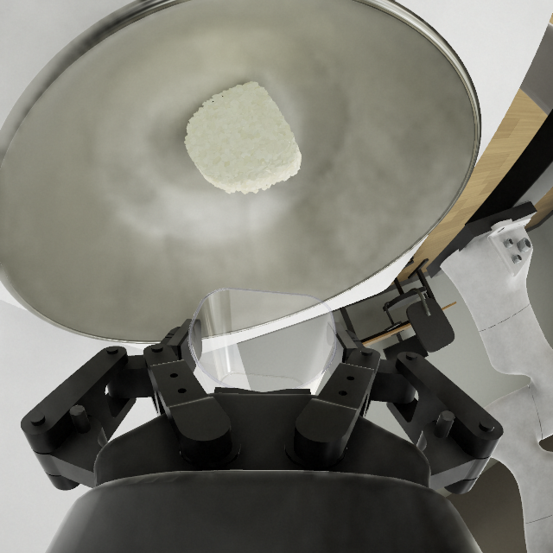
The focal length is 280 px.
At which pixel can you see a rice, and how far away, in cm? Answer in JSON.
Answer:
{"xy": [223, 146], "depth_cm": 11.7}

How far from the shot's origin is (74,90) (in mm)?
64

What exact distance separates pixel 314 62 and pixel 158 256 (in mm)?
163

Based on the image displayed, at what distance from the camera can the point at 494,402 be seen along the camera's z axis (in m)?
0.367

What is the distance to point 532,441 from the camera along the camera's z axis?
0.843 ft

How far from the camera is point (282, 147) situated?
111 mm

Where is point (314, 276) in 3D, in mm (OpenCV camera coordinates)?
(30, 0, 222)

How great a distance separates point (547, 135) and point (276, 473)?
0.506 m

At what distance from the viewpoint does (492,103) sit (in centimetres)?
17.4

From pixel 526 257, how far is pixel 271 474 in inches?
21.78

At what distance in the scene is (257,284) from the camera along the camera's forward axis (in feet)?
0.748

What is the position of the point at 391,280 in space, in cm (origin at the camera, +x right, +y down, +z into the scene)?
(27.4, 0.9, 63.3)

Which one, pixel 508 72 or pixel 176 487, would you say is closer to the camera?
pixel 176 487

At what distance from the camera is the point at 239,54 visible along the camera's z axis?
10.7cm

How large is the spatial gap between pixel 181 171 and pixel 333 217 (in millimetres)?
116

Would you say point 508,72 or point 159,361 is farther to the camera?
point 508,72

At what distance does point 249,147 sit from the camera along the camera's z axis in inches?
4.50

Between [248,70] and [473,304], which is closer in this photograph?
[248,70]
